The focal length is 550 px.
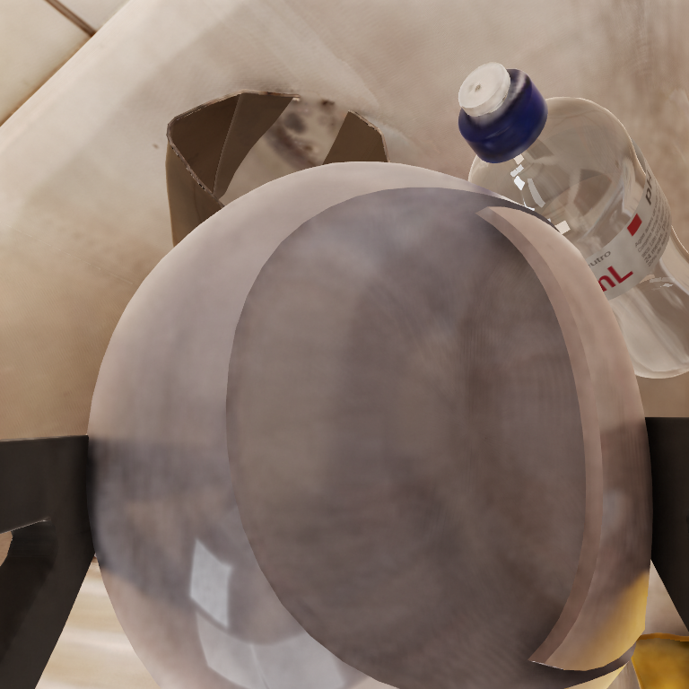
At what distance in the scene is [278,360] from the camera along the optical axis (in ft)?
0.228

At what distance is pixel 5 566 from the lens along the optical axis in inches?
2.67

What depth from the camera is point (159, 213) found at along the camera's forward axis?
0.379 metres

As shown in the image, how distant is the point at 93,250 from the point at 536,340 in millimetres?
380

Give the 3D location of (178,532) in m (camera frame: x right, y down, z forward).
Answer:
(-0.019, 0.021, 0.062)

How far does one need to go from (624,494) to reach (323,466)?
3.8cm

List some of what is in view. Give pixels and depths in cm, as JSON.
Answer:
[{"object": "dark brown container", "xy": [195, 185], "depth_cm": 27.1}]

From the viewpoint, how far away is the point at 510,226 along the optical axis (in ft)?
0.261

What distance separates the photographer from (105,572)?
0.074m

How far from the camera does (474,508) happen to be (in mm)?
86

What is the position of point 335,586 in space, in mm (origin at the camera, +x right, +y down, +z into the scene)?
(-1, 28, 65)

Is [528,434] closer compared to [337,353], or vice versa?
[337,353]

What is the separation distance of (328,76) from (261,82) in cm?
3.6

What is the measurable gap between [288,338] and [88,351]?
37.6 centimetres

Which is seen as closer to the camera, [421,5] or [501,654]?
[501,654]

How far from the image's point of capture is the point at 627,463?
6.9cm

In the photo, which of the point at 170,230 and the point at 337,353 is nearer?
the point at 337,353

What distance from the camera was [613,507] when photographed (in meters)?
0.067
